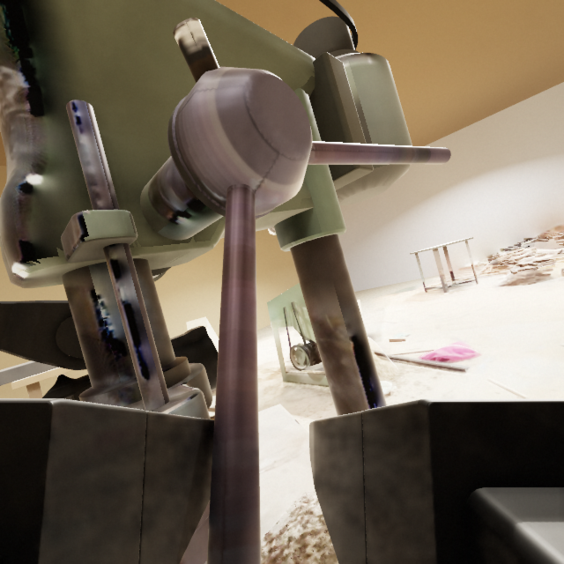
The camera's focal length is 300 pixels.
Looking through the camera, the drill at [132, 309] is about 14.7 cm away.
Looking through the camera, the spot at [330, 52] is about 43.6 cm away.
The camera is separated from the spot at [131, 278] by 15.0 cm.
